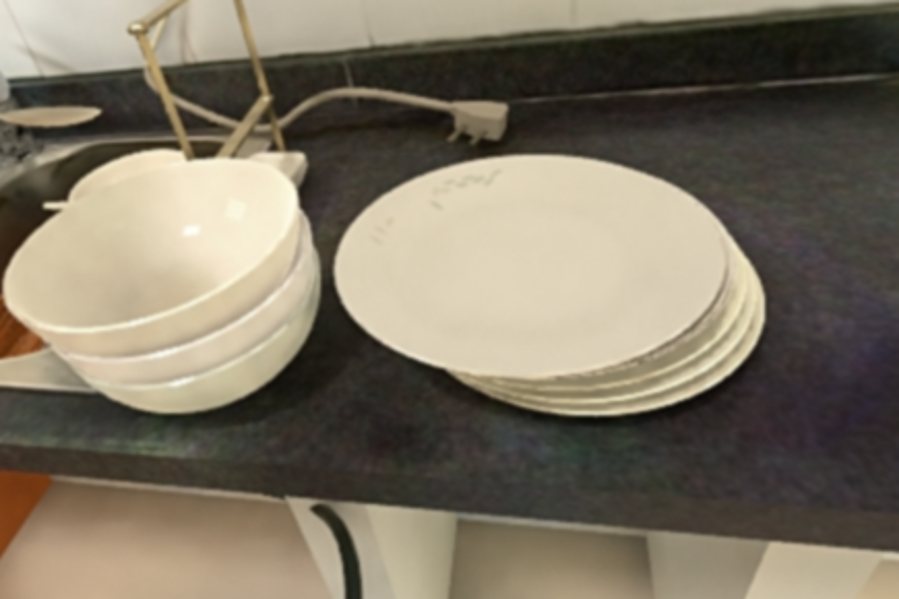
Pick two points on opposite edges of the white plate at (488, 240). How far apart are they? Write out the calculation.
Real size ≈ 19.4 cm
Opposite edges: (334, 266), (725, 266)
Apparent size = 725 − 334 = 391 px
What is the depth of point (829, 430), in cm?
28.8
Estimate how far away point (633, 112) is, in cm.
56.0
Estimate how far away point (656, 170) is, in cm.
48.1
